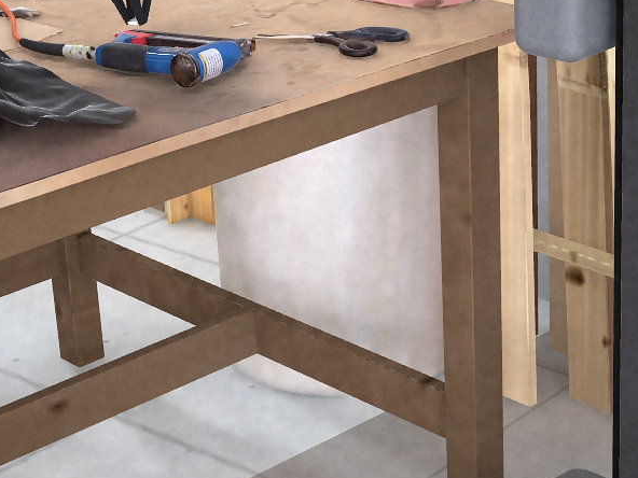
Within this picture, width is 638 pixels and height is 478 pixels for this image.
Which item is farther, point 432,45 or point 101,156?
point 432,45

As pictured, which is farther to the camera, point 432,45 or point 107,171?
point 432,45

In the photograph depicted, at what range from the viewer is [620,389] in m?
2.10

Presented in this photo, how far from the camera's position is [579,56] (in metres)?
1.96

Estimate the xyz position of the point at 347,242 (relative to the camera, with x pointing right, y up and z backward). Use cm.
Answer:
(4.8, -0.6, -311.6)

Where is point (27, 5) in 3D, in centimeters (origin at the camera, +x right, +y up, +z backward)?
(-40.8, 32.6, -256.9)

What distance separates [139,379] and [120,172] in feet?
2.72

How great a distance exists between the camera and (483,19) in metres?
2.39

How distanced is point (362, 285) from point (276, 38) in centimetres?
89.0

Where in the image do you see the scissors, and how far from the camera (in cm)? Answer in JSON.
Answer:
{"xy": [392, 32], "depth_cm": 233.0}

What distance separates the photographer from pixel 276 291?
3.19 meters

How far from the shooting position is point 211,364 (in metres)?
2.92

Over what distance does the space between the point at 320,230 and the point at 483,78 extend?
751 millimetres

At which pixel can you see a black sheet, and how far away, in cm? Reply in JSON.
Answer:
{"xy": [21, 94], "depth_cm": 214.5}

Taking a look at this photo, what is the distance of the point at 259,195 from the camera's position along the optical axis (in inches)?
123.23

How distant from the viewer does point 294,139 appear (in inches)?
87.63

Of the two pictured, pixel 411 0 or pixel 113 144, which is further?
pixel 411 0

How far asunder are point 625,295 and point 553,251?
3.241ft

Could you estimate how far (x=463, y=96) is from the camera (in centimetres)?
241.3
